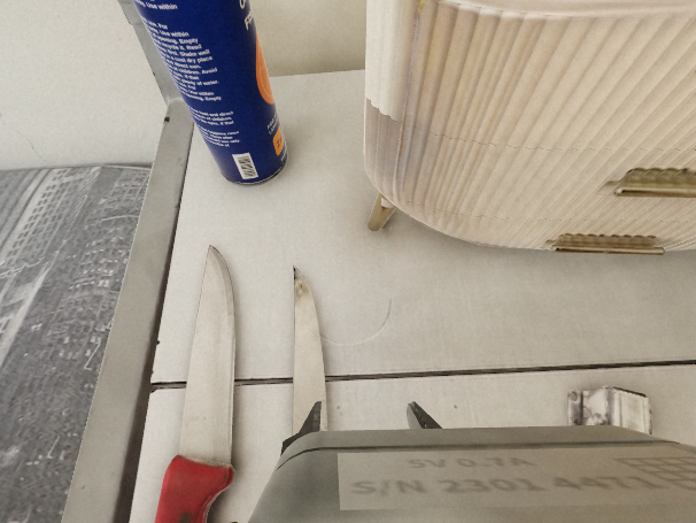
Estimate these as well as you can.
- the red handled knife at pixel (x=209, y=367) horizontal side vs hand: left
- the purple handled knife at pixel (x=316, y=392) horizontal side vs hand: left
- the spot at (x=74, y=105) horizontal side vs hand: left
- the blue spray can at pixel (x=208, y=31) horizontal side vs hand: left
- the spot at (x=159, y=148) horizontal side vs hand: left
- the spot at (x=489, y=231) horizontal side vs hand: right
- the blue spray can along-axis offset from the fingertips (m): 0.055
- TCP approach offset of the red handled knife at pixel (x=209, y=367) (m): 0.068
